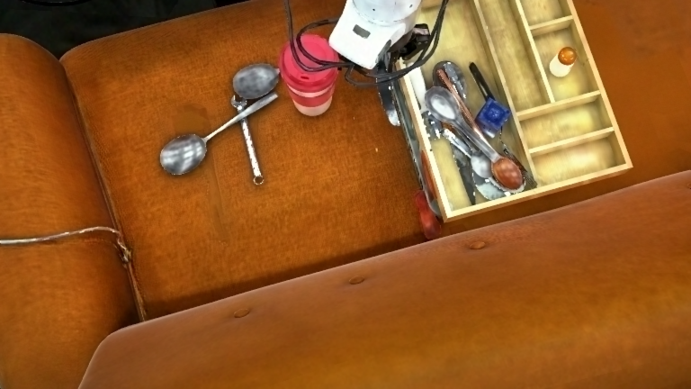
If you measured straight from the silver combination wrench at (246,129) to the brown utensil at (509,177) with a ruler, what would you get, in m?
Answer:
Approximately 0.46 m.
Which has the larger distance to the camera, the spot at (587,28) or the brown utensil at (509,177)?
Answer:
The spot at (587,28) is the farther one.
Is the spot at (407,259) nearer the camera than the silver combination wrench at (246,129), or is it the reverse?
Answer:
That's the spot at (407,259).
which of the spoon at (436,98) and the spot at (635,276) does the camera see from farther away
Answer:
Probably the spoon at (436,98).
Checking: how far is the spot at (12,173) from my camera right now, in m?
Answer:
Roughly 1.24 m.
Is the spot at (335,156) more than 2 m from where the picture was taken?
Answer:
nope
